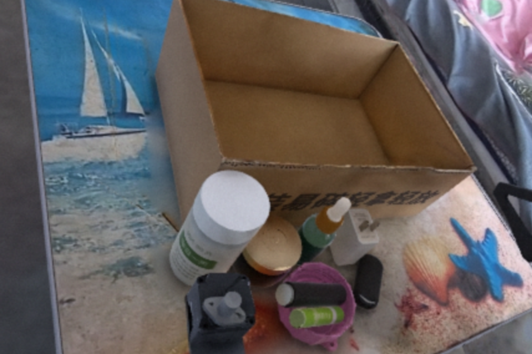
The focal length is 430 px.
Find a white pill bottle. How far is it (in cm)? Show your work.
Position in the image: (194, 249)
Opposite edges: (176, 237), (229, 268)
Apparent span = sqrt((229 - 176)^2 + (268 - 237)^2) = 61 px
True span ≈ 4.7 cm
Depth = focal length * true span / apparent span = 430 * 4.7 / 61 = 33.1 cm
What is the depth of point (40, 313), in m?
0.677
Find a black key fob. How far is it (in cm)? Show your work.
Position in the image: (363, 284)
Opposite edges: (353, 279), (381, 284)
Apparent span = sqrt((381 - 353)^2 + (284 - 279)^2) = 28 px
True span ≈ 3.0 cm
Depth = focal length * true span / apparent span = 430 * 3.0 / 28 = 46.1 cm
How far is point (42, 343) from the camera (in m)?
0.656
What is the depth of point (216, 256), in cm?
31.2
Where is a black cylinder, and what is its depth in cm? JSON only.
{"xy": [299, 291], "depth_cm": 34.3}
